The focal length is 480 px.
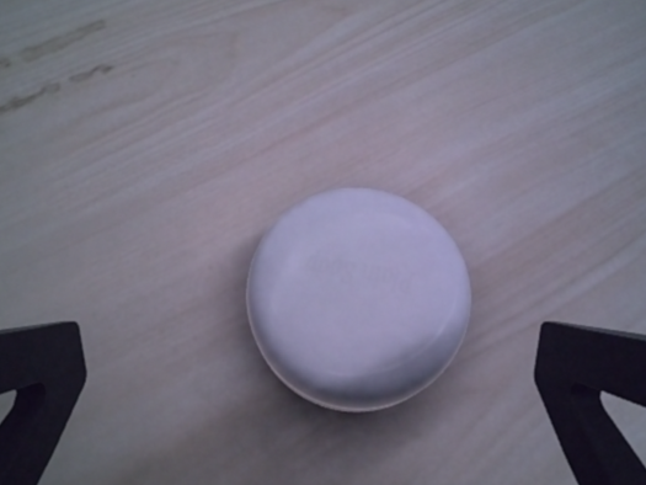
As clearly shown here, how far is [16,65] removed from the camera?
0.678ft

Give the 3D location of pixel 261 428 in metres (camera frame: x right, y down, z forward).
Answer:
(-0.019, 0.059, 0.150)

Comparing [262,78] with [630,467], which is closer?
[630,467]

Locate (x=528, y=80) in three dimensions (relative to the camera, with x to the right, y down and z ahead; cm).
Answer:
(9.0, -7.1, 20.8)

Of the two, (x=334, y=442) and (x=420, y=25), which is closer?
(x=334, y=442)

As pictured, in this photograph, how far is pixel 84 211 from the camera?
180 millimetres

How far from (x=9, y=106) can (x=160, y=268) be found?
10.2 centimetres

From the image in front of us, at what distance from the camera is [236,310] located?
16.5 centimetres

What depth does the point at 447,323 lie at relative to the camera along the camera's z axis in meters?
0.128

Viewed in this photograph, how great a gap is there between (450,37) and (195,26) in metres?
0.117

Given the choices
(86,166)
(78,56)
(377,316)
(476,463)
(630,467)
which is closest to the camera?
(630,467)

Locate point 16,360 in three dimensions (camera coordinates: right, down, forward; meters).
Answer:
(-0.052, 0.020, 0.080)

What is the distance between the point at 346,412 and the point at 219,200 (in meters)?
0.090

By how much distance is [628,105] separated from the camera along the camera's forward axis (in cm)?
20.3

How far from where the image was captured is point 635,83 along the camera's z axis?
0.683 ft

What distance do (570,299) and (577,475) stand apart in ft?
0.311

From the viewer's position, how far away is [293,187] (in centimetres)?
18.5

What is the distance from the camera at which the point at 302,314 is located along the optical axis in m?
0.127

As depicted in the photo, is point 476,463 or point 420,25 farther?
point 420,25

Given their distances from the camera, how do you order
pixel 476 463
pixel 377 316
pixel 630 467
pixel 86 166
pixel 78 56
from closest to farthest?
1. pixel 630 467
2. pixel 377 316
3. pixel 476 463
4. pixel 86 166
5. pixel 78 56

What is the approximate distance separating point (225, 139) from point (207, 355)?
8.6 cm

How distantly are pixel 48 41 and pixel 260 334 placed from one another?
0.579 ft

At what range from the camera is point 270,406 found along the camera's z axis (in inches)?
6.03
